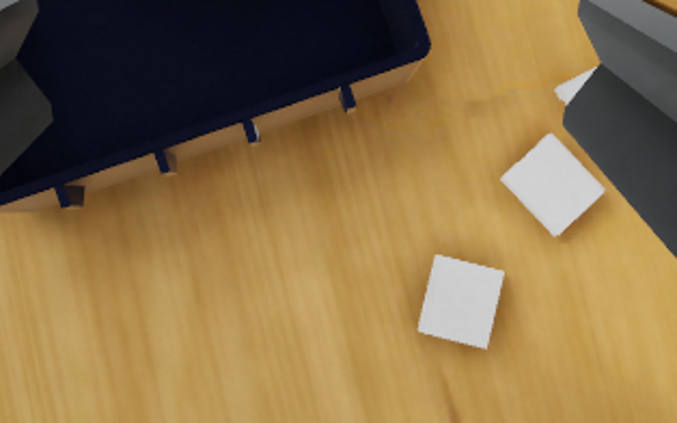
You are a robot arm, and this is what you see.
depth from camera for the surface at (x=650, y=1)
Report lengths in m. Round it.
0.11 meters
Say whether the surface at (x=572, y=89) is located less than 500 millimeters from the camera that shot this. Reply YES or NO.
YES
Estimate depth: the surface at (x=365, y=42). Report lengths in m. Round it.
0.22 meters
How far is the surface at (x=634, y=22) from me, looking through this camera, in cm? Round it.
10 centimeters
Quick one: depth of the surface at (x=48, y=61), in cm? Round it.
22 centimeters
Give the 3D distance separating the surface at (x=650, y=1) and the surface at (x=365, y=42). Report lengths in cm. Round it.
12 centimeters
